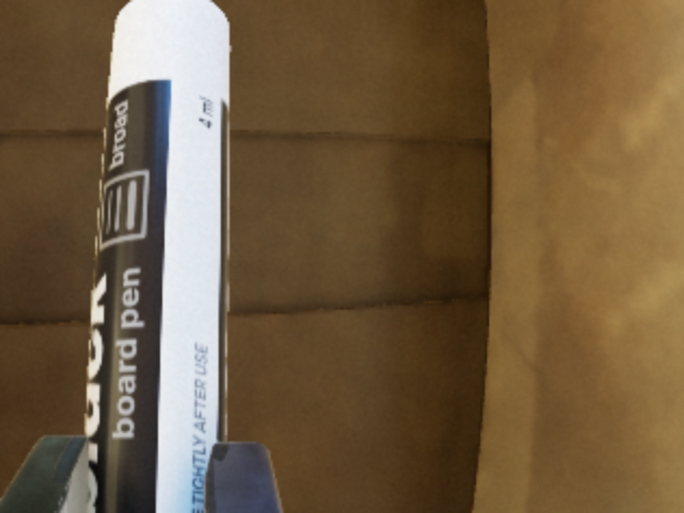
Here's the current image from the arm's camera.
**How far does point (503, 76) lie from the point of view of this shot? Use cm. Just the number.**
34.3

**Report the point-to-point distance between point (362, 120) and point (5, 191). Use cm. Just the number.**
21.5

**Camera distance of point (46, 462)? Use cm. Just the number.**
6.6

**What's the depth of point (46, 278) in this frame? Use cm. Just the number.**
34.2

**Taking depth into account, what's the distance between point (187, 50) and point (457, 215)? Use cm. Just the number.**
37.8

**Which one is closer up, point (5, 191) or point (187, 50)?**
point (187, 50)

